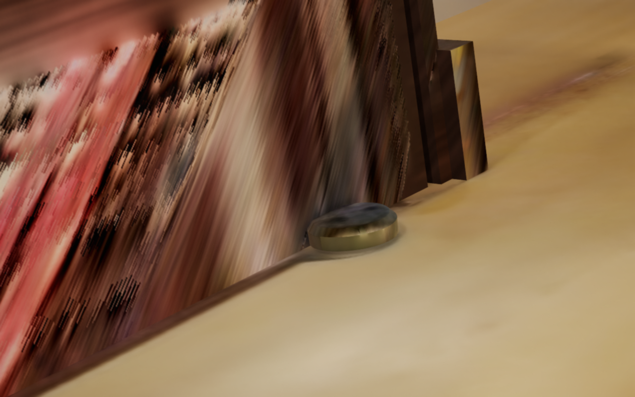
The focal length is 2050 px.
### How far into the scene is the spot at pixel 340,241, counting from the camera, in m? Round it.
2.1

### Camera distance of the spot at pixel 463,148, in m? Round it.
2.2

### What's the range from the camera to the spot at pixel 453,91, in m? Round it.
2.2

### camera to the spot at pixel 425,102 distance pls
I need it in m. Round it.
2.2

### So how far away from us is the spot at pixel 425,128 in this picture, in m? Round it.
2.2

